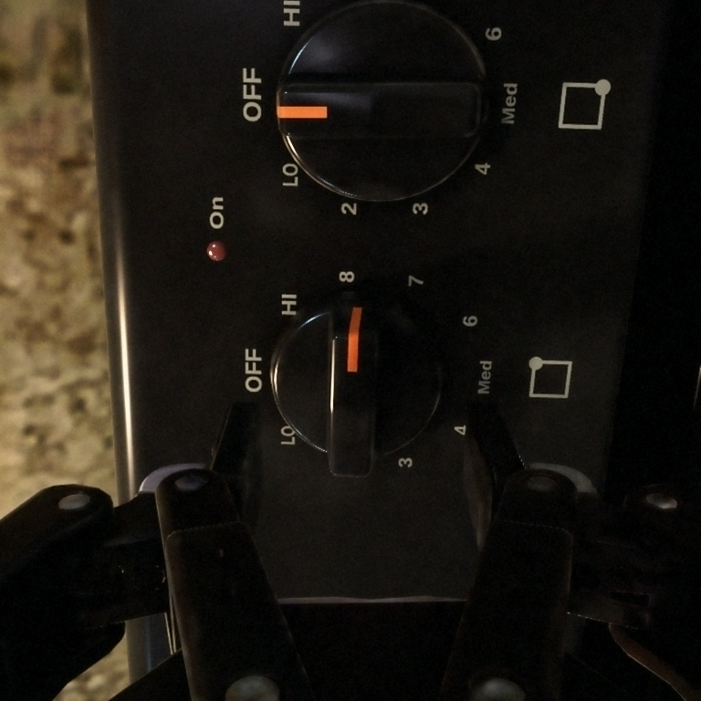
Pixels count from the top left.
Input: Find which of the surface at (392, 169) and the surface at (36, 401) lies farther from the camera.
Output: It's the surface at (36, 401).
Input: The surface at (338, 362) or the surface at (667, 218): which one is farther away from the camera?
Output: My answer is the surface at (667, 218).
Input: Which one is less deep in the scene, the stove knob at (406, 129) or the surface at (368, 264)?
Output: The stove knob at (406, 129) sits closer.
